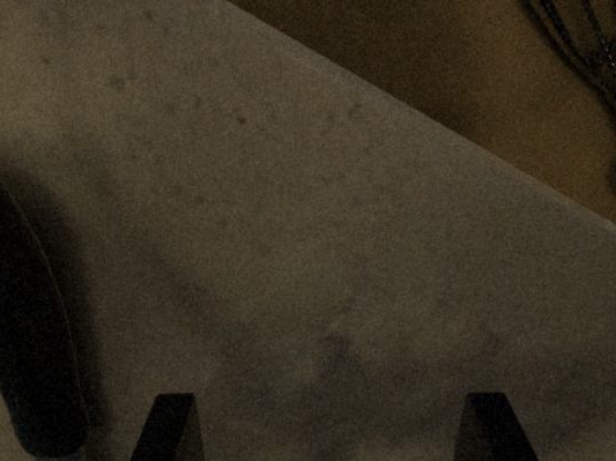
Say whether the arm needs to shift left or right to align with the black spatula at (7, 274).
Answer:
left
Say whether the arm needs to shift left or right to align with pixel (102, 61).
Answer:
left
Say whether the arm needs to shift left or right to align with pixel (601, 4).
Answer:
right
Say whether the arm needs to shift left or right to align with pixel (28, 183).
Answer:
left
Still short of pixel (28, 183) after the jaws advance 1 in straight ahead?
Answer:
Yes
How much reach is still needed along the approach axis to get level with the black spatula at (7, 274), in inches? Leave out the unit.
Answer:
1.8
